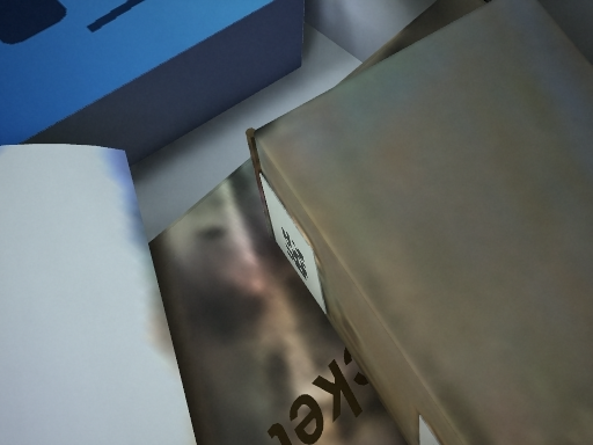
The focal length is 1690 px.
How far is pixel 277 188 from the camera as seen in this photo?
0.441 metres

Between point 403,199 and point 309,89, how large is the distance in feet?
0.629

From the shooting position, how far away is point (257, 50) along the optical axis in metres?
0.587

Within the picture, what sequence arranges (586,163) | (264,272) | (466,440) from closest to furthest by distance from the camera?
(466,440), (586,163), (264,272)

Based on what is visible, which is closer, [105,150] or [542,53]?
[542,53]

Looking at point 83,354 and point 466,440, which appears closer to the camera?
point 466,440

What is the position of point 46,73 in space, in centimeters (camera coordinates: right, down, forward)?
(-8.2, -4.9, 55.5)

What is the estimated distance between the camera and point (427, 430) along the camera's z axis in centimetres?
41.0

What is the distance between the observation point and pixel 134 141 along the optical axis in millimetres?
582

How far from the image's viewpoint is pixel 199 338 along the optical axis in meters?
0.463

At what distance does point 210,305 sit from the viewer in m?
0.469

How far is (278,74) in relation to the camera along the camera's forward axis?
60.8 cm

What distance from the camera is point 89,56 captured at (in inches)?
21.97

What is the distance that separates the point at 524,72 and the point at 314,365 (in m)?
0.096

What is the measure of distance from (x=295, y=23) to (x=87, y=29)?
0.243ft

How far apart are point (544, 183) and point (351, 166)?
0.049 metres

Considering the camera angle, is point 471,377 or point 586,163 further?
point 586,163

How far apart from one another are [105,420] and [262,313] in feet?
0.194

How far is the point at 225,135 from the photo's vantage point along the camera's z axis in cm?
59.9

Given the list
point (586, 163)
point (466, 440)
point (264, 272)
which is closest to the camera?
point (466, 440)

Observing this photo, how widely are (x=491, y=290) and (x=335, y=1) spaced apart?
0.711ft

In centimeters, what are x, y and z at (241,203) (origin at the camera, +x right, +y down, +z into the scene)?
(-1.6, -0.6, 48.7)

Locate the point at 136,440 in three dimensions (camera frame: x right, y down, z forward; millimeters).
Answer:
(-41, 55, 428)
